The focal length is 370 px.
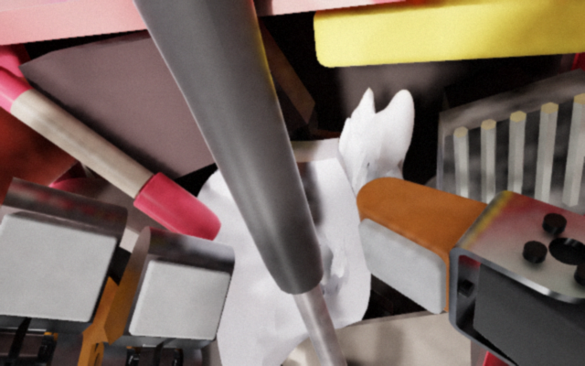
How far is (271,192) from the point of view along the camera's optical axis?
0.094m

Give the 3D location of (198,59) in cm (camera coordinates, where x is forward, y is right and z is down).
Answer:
(7.3, -1.9, -2.5)

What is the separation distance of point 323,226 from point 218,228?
39mm

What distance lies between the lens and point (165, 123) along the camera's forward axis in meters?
0.124

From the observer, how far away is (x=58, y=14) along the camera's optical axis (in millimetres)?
98

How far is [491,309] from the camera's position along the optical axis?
81 millimetres

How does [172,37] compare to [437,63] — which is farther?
[437,63]

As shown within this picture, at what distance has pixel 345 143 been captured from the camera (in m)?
0.116

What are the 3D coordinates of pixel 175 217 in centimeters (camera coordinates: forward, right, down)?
(13.0, -4.1, 1.2)

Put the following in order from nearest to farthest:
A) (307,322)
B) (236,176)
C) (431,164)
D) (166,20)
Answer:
1. (166,20)
2. (236,176)
3. (307,322)
4. (431,164)

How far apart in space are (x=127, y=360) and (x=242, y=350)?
0.230 ft

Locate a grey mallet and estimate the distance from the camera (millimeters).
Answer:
(218, 56), 73 millimeters

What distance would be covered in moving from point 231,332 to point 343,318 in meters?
0.052

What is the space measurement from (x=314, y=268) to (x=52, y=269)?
71mm

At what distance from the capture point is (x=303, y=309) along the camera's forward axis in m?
0.129

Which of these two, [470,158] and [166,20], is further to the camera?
[470,158]

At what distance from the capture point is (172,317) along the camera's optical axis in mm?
107

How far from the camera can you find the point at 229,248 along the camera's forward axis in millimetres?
125

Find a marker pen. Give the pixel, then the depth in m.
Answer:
(103, 164), 0.126 m
